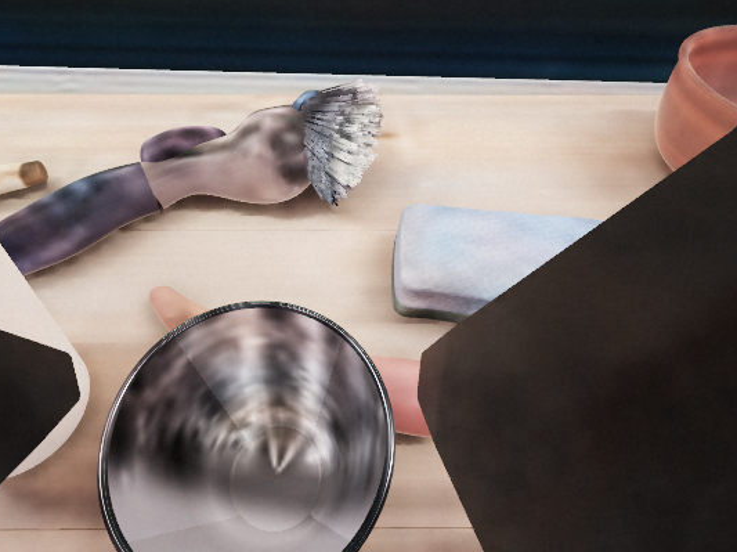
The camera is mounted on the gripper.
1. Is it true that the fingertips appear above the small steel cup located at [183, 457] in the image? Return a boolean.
true
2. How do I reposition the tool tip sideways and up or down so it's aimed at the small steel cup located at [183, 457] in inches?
1.1 inches to the left; 1.8 inches down
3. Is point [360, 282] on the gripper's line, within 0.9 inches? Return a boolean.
false
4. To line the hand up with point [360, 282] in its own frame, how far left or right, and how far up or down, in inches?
1.5 inches to the right; 1.0 inches down
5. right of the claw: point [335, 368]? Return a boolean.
true
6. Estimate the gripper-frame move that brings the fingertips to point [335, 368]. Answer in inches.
0.8 inches to the right; 0.7 inches down; 1.1 inches forward
